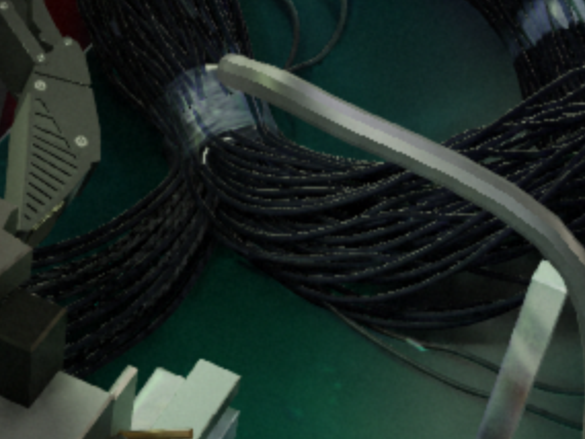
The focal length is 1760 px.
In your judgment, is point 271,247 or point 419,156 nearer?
point 419,156

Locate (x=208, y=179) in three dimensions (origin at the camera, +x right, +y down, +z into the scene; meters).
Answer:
(-0.040, -0.019, 0.841)

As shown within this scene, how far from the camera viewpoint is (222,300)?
2.705 feet

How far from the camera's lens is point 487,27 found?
101.5 centimetres

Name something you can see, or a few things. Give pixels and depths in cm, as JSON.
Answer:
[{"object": "soldering iron station", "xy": [46, 417], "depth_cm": 52.2}]

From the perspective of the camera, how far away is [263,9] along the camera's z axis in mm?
997

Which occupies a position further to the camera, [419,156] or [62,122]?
[62,122]

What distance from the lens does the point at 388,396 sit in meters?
0.795

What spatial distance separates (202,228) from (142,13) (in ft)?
0.448

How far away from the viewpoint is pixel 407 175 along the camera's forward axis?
79.7cm

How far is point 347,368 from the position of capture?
804 millimetres

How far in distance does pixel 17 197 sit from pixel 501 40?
1.311ft

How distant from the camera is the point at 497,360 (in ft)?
2.696

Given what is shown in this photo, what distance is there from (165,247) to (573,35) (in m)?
0.265

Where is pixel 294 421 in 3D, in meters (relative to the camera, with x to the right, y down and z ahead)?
(0.001, 0.089, 0.776)

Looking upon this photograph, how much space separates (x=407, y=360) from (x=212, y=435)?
6.98 inches

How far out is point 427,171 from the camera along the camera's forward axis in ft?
1.422
